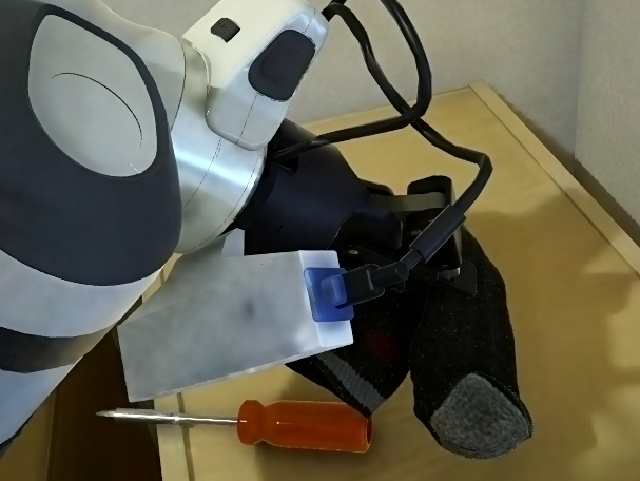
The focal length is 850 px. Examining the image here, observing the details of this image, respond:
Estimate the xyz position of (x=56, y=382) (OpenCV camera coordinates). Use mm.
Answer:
(-89, 48, 291)

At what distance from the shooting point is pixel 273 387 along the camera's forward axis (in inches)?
23.94

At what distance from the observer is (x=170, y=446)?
22.49 inches

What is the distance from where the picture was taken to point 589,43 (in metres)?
0.906

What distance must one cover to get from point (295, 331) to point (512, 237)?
425 mm

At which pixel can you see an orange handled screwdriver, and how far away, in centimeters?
(312, 428), 54.0 centimeters

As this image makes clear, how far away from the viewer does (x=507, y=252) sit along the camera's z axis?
0.694 m

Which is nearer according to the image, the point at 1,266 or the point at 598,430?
the point at 1,266

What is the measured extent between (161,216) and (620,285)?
47.4 centimetres

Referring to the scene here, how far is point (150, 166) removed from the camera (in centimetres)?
26.5

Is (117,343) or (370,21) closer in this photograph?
(370,21)

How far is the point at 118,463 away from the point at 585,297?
494 millimetres

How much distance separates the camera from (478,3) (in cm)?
87.8

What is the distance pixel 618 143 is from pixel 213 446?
21.98 inches

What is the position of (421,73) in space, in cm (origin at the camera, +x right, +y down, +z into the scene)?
(3.9, -6.4, 32.0)

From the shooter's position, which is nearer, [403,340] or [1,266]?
[1,266]

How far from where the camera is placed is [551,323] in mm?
622

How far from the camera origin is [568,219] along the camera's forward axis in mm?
718
